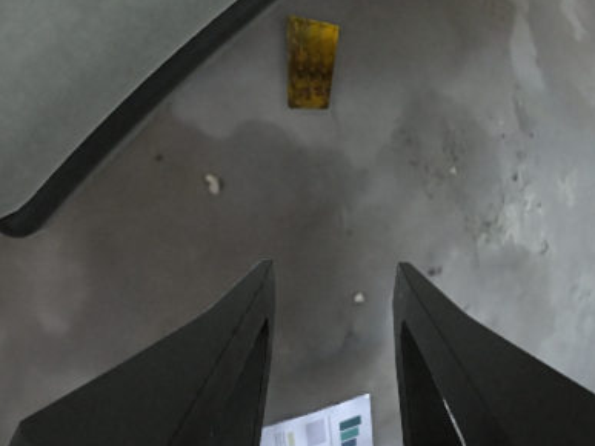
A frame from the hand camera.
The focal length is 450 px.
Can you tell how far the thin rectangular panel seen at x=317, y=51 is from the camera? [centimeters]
39.4 centimetres.
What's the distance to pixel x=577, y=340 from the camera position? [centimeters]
51.9 centimetres.
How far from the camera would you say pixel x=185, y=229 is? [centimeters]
37.8 centimetres.
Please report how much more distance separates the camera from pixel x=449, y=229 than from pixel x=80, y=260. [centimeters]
9.1 centimetres.
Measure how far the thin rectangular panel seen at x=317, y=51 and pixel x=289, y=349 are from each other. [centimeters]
27.8 centimetres.
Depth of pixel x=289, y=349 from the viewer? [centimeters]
41.0 centimetres.
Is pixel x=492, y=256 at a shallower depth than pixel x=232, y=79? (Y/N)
N.
